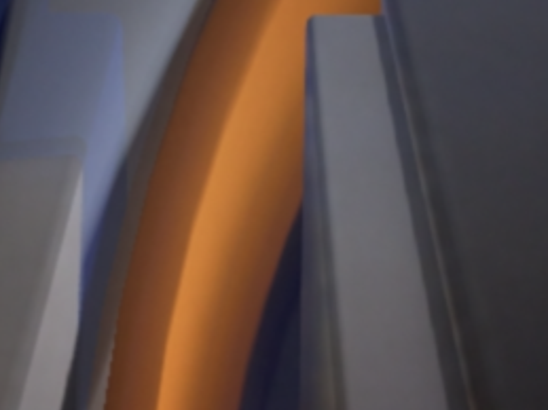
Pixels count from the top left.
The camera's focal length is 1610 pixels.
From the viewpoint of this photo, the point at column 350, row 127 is 5cm away.
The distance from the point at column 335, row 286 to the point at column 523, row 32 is 2cm.
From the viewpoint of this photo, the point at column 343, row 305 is 4cm away.
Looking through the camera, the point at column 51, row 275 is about 4cm away.
